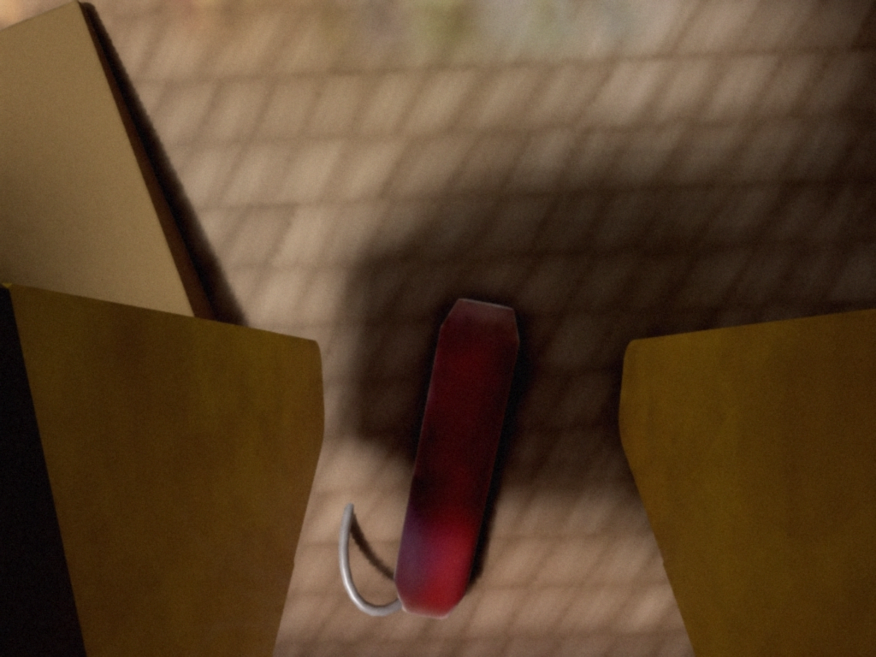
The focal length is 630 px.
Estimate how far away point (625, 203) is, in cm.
10.3
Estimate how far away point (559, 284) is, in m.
0.106
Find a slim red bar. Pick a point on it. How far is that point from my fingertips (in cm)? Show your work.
Where the fingertips would meet: at (472, 386), depth ~ 9.1 cm
Slim red bar: at (443, 538), depth ~ 10.5 cm
Ahead = object depth - fingertip depth = 10.5 - 9.1 = 1.4 cm
Right of the fingertips ~ -0.4 cm
Down from the fingertips ~ 2.6 cm
Straight-line distance = sqrt(ahead**2 + right**2 + down**2) = sqrt(1.4**2 + (-0.4)**2 + 2.6**2) = 3.0 cm
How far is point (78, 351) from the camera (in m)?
0.034
